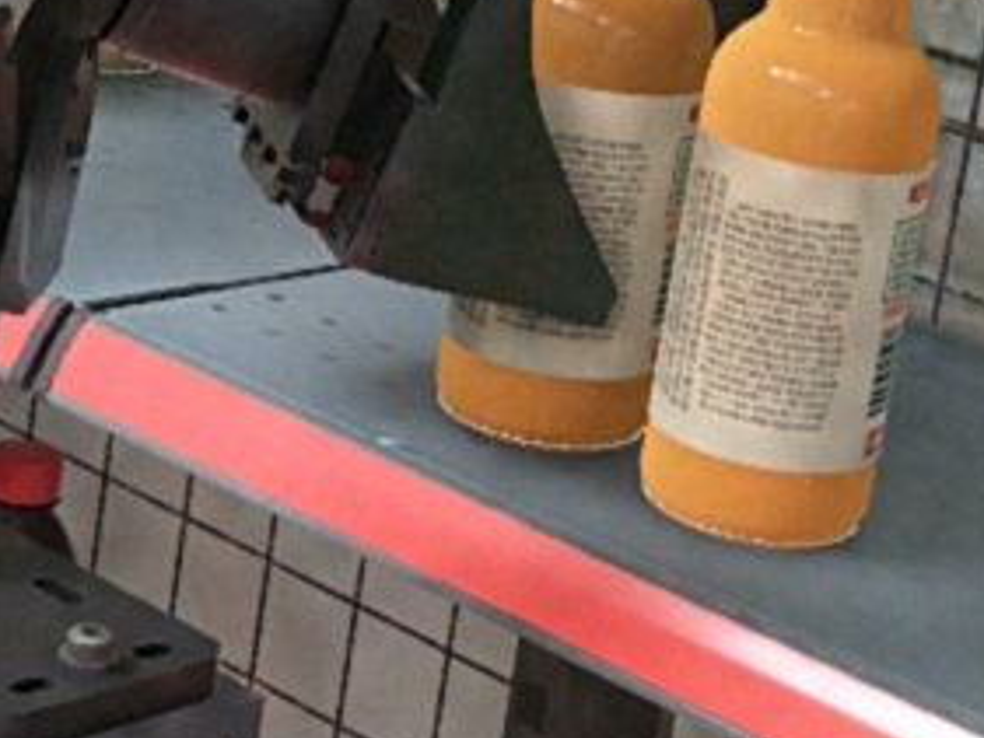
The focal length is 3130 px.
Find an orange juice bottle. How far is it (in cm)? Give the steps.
Pixel: (779, 113)
Opposite edges: (686, 183), (920, 227)
Size in pixels = sqrt((920 - 686)^2 + (227 - 183)^2) = 238 px
Real size ≈ 6.4 cm
Distance = focal length * real size / size in pixels = 3130 * 6.4 / 238 = 84.2 cm
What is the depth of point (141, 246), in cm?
103.3
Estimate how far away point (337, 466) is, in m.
0.88
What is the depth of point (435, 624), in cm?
135.8
